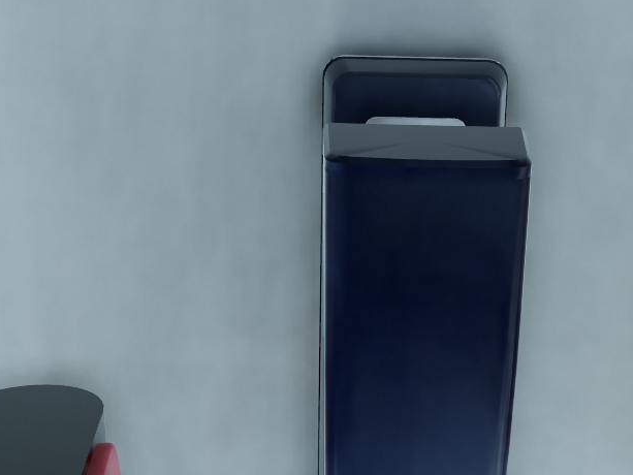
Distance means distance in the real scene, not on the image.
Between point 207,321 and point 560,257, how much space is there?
6.6 centimetres

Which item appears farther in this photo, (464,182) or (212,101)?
(212,101)

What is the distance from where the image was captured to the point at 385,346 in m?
0.155

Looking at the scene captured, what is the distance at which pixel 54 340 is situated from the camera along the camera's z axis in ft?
0.708

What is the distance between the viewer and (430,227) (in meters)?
0.150

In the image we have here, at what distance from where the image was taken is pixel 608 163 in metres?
0.202

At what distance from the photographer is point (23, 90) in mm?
204

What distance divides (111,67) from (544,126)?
3.00 inches

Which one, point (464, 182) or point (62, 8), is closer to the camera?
point (464, 182)

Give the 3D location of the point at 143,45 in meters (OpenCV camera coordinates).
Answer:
(-0.030, -0.033, 0.201)

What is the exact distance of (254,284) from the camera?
21.1 centimetres

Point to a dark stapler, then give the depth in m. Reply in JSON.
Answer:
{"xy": [421, 334], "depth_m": 0.154}

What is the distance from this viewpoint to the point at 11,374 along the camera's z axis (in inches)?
8.58

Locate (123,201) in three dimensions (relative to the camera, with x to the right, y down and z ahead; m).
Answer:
(-0.034, -0.006, 0.208)

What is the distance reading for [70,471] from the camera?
168 millimetres

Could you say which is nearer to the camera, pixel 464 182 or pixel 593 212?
pixel 464 182

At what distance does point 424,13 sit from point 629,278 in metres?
0.061
